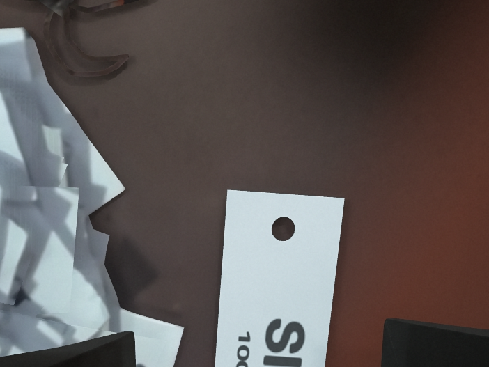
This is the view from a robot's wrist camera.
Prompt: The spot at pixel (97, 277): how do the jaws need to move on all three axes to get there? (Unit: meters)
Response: 0.044 to the left, 0.000 up and 0.046 forward

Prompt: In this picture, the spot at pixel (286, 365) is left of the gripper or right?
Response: right

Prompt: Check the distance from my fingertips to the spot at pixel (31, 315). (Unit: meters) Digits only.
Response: 0.069

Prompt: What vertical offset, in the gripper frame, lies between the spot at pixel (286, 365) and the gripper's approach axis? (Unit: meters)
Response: 0.030 down

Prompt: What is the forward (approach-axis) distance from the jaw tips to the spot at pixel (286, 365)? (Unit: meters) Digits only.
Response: 0.049

